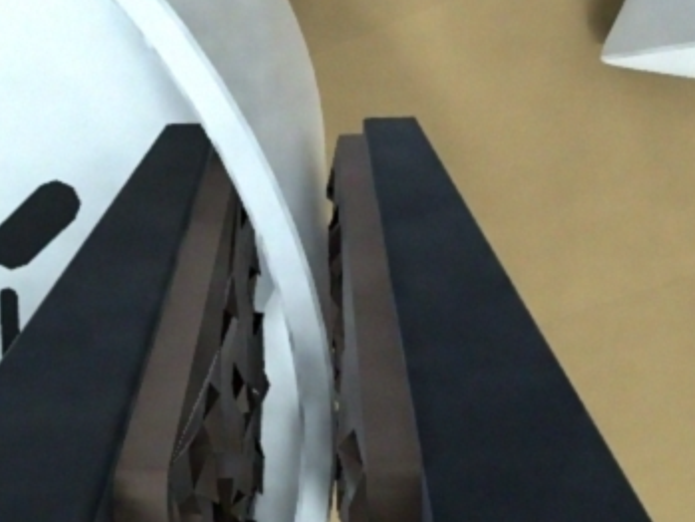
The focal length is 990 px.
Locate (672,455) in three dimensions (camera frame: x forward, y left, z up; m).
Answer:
(0.180, -0.059, -0.035)

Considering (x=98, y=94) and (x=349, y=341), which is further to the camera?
(x=98, y=94)

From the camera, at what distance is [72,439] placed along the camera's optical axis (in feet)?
0.12

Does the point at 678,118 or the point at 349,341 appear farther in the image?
the point at 678,118

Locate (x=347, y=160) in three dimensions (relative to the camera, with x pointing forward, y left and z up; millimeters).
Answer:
(69, 0, 7)

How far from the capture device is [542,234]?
0.536 feet

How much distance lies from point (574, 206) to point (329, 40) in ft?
0.16

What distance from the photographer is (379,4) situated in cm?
14.9

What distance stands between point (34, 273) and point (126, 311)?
0.258 feet

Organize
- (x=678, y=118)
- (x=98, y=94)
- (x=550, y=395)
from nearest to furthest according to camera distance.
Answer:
1. (x=550, y=395)
2. (x=98, y=94)
3. (x=678, y=118)

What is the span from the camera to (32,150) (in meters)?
0.11

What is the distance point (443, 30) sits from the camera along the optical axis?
15.1 cm

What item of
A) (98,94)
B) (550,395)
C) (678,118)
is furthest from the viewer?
(678,118)

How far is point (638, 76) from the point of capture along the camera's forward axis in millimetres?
153

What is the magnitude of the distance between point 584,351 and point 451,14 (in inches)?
2.46

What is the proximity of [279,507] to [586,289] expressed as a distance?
10.5cm

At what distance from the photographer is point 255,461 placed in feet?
0.23

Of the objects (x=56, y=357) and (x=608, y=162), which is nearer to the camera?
(x=56, y=357)

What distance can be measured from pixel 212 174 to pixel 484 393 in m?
0.03

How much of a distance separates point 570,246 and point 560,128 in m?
0.02

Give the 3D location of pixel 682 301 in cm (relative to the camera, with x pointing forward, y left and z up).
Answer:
(16.8, -5.6, -0.7)

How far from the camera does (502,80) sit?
15.4 cm

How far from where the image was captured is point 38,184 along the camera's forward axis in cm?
11.5
